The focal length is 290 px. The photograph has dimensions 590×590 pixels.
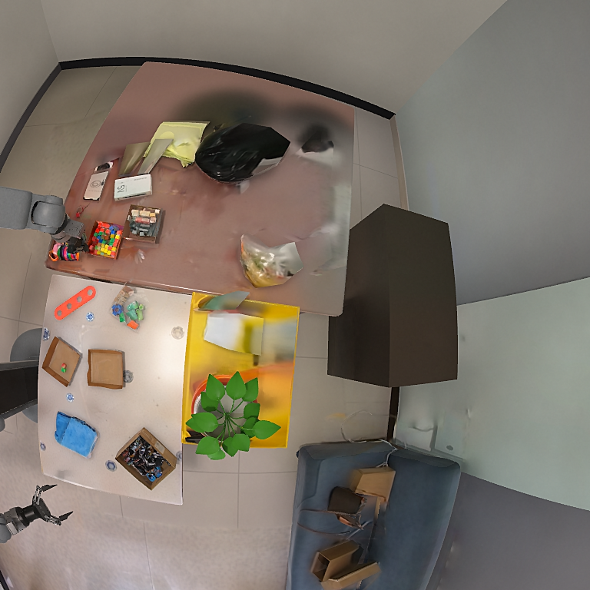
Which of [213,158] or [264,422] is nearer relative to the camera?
[264,422]

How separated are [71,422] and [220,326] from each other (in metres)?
0.685

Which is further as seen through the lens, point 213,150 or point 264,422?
point 213,150

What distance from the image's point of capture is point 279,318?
91.0cm

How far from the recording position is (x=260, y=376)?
34.05 inches

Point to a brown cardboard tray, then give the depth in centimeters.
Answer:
(71, 357), 81.1 centimeters

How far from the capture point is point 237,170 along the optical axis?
1.038 meters

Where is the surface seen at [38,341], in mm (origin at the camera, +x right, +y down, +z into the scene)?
(-1401, 253, 1112)

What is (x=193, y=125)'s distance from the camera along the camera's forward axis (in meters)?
1.064

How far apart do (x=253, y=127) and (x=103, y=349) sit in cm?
107.1

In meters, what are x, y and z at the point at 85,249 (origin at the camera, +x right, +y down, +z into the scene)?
(-0.702, -0.153, 0.779)

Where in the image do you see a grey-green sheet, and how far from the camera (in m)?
(220, 303), 0.849 m

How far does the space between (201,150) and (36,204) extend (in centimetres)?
69.2

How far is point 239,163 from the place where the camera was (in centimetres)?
103.8

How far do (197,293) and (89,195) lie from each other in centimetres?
65.9

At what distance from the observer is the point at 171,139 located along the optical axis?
1.012 metres

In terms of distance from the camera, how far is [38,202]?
49.2 cm

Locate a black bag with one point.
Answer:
[229,153]

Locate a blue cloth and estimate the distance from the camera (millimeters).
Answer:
(85, 440), 754 millimeters

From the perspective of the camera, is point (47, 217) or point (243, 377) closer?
point (47, 217)

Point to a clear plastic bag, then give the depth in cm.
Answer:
(278,263), 103.5 cm

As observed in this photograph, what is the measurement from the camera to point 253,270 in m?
1.034
